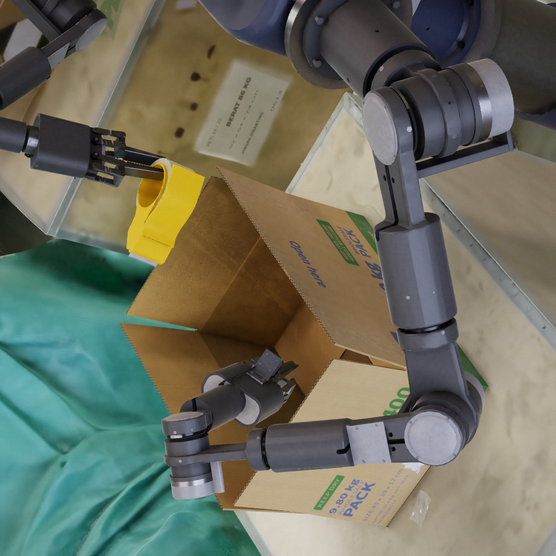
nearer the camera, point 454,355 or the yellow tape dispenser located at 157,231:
point 454,355
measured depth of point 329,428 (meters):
2.5
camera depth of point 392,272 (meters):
2.5
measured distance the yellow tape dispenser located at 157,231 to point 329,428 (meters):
0.7
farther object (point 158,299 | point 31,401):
point 31,401
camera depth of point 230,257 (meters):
3.3
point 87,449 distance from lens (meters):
3.8
